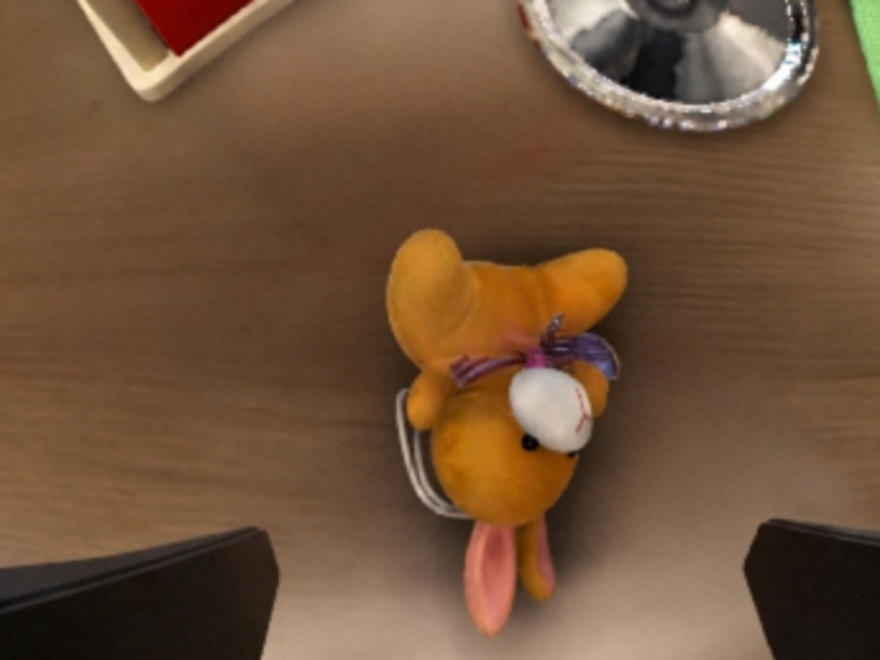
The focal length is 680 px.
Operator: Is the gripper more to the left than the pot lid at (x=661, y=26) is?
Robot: Yes.
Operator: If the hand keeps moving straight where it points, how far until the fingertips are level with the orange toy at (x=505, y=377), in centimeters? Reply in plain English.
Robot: The gripper's remaining advance to be level with the orange toy at (x=505, y=377) is 5.5 centimeters.
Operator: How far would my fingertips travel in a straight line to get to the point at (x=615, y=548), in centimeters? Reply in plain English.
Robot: Distance from the claw tips to the point at (x=615, y=548) is estimated at 7.1 centimeters.
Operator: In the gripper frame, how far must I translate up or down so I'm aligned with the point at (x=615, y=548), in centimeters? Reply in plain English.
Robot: The up/down move of the end effector in its own frame that lines it up with the point at (x=615, y=548) is 5.1 centimeters down.
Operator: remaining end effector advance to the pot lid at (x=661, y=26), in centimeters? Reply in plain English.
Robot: Counting only the direction the gripper points, the pot lid at (x=661, y=26) is ahead of the jaw tips by 13.6 centimeters.
